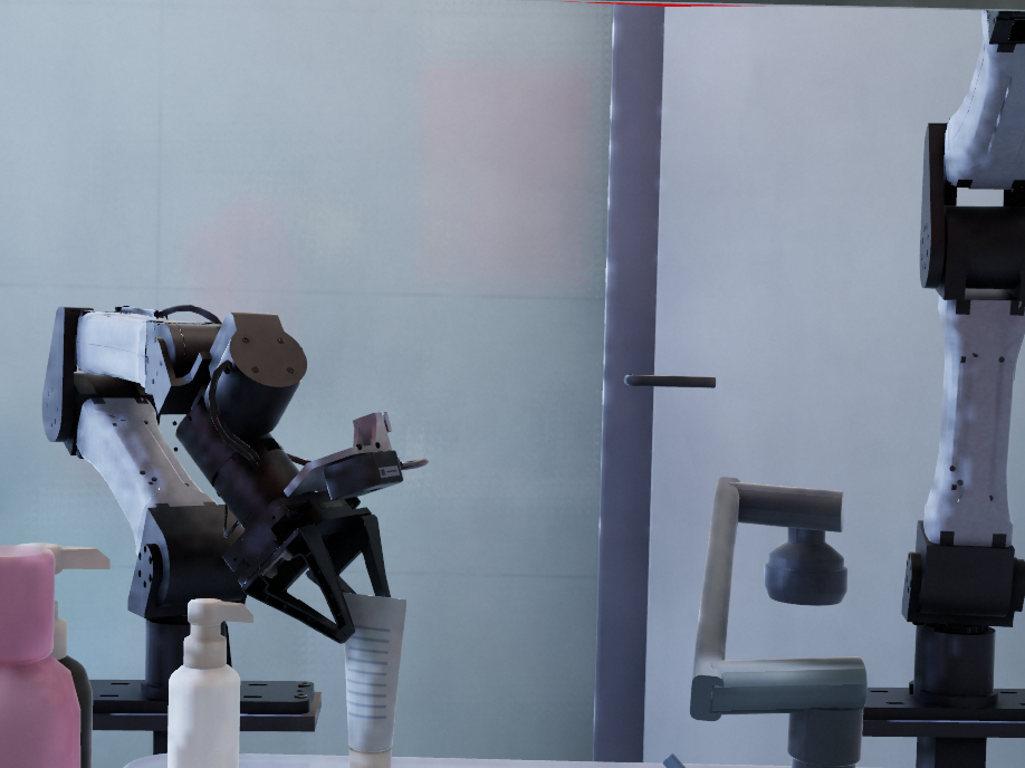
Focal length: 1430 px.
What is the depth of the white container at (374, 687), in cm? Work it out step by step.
Real size ≈ 3.8 cm
Endpoints: (346, 687), (398, 687)
Apparent size = 398 - 346 = 52 px
Distance = focal length · real size / apparent size = 1430 · 3.8 / 52 = 104.5 cm
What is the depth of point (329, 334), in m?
2.059
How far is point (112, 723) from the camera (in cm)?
109.5
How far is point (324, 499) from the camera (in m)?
1.029
